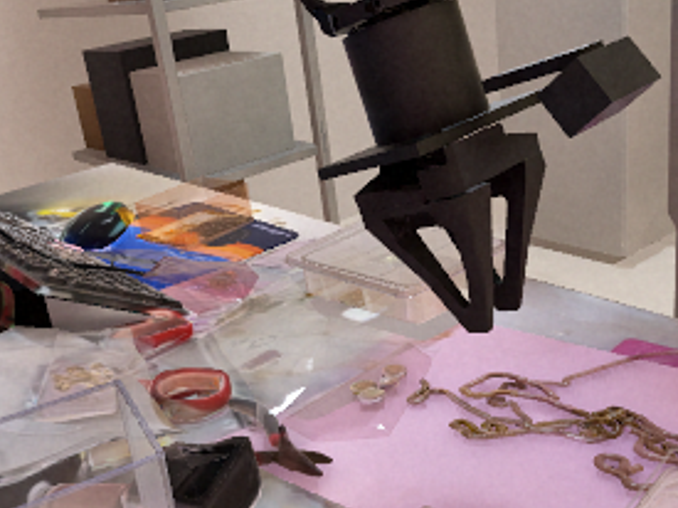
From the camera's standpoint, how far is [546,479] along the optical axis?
0.441 metres

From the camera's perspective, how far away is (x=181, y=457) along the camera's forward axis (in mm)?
457

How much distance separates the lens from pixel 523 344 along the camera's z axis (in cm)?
58.3

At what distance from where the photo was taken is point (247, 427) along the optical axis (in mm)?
524

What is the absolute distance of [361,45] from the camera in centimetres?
38.1

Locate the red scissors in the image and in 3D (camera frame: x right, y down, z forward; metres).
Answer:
(193, 381), at (-0.100, 0.087, 0.571)

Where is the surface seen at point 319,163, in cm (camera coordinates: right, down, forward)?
(-5.3, -23.8, 221.5)

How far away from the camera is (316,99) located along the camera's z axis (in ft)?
7.046

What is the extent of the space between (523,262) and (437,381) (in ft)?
0.510

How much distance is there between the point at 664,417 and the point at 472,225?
0.653ft

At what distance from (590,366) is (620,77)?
0.264 metres

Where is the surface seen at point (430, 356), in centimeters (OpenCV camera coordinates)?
(6.3, 7.1, 58.3)

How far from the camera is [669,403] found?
494mm

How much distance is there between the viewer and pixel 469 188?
14.54 inches

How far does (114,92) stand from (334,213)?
668 millimetres
